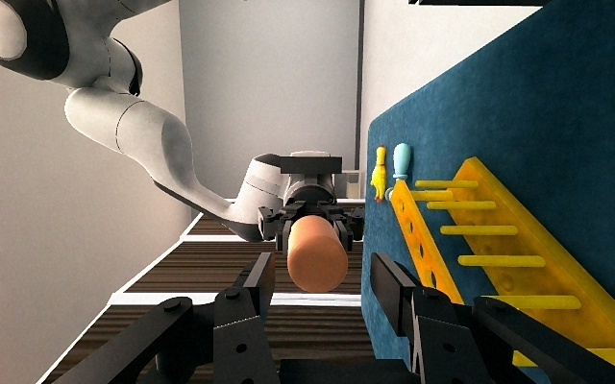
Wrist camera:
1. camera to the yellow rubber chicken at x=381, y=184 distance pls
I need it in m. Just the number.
0.562
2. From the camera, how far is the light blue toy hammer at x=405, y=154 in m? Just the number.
0.419
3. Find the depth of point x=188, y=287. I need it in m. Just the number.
0.938
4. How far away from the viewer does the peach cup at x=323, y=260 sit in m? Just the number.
0.128
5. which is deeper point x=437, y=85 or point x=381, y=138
point x=381, y=138
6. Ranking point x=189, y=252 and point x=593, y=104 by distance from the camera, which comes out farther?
point x=189, y=252
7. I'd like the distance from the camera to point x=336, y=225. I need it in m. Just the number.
0.191
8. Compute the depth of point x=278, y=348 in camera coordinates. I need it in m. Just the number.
0.710
